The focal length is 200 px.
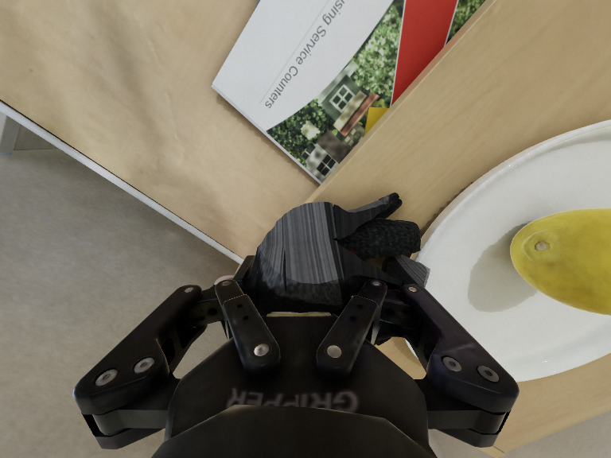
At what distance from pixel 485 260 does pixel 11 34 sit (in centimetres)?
39.7

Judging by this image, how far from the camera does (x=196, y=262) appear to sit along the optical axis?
340mm

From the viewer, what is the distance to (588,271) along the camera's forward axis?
11.3 cm

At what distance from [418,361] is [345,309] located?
0.733ft

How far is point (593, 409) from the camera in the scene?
292 millimetres

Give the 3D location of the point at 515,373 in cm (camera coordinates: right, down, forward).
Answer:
(23.8, 16.3, 22.6)

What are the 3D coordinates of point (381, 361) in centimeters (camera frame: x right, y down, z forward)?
(2.8, 4.8, 7.3)

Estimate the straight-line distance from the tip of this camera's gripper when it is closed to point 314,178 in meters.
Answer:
0.074

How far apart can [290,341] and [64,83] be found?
0.800ft

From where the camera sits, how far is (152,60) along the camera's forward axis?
0.146 meters

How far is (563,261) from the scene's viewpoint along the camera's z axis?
12.1cm

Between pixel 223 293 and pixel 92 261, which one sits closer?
pixel 223 293

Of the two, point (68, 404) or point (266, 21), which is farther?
point (68, 404)

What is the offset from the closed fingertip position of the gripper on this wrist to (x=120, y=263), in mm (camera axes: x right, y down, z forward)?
(-233, 16, 83)

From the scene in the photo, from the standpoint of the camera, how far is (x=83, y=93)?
153mm

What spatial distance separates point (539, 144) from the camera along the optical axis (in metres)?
0.129

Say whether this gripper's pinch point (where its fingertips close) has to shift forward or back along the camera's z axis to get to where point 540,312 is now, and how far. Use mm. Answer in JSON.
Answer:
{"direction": "forward", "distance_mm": 29}

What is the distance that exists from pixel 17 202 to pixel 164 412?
13.28 inches

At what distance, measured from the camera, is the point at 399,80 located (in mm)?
150

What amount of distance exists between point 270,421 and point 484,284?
22.8 centimetres

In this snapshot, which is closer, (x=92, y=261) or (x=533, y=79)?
(x=533, y=79)

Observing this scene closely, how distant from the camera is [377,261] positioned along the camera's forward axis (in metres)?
0.179

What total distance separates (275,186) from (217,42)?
0.359 feet

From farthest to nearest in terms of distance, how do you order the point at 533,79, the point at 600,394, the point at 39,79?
the point at 600,394, the point at 39,79, the point at 533,79

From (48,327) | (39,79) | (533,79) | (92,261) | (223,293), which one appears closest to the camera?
(223,293)

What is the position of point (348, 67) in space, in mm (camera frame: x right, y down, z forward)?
(31, -118, 146)

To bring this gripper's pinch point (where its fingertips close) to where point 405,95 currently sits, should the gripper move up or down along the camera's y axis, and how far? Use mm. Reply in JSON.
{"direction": "up", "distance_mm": 117}
